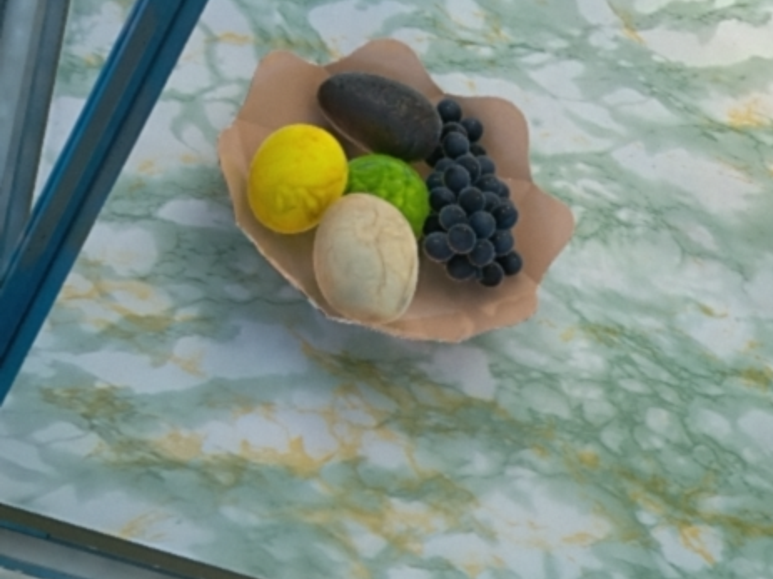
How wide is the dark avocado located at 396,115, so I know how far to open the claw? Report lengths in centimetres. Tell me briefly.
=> The physical width of the dark avocado located at 396,115 comes out to 5cm.
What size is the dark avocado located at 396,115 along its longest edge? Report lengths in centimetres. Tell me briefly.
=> The longest side of the dark avocado located at 396,115 is approximately 9cm.
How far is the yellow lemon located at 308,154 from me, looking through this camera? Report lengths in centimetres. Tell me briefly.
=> The estimated depth of the yellow lemon located at 308,154 from the camera is 314cm.
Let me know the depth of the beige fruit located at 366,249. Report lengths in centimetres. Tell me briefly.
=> The z-distance from the camera to the beige fruit located at 366,249 is 312cm.
